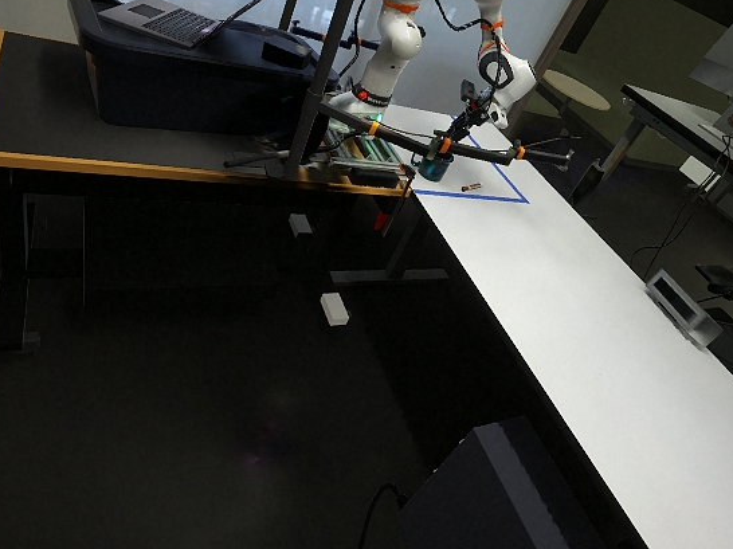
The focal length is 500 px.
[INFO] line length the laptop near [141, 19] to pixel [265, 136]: 0.42 m.
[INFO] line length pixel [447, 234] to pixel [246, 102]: 0.68 m.
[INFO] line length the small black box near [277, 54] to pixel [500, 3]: 0.66 m.
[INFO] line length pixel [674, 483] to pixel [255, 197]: 1.40 m.
